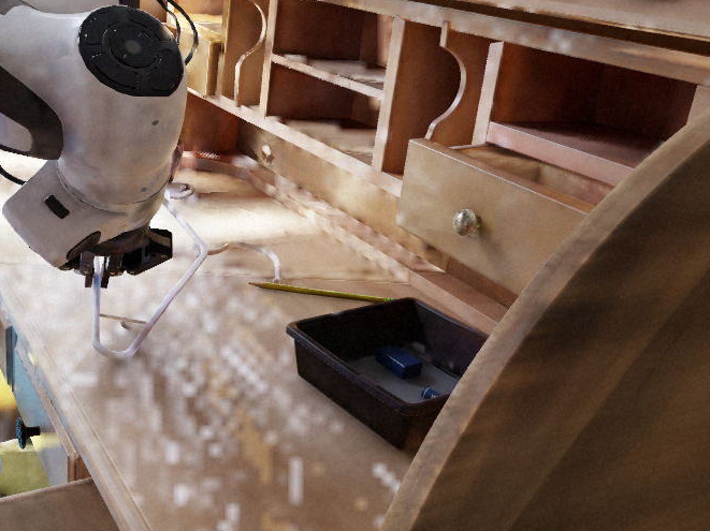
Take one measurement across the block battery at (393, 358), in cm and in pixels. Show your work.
True size ≈ 4.9 cm
Edge pixels: (378, 348), (419, 375)
Size in the image = √((419 - 378)² + (375 - 348)²) = 49 px
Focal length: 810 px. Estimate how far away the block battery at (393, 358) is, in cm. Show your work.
Depth = focal length · true size / size in the image = 810 · 4.9 / 49 = 81.0 cm
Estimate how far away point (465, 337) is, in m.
0.79
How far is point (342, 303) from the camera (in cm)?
94.5
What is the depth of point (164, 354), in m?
0.79
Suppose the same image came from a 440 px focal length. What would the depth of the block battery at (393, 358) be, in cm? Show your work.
Depth = focal length · true size / size in the image = 440 · 4.9 / 49 = 44.0 cm
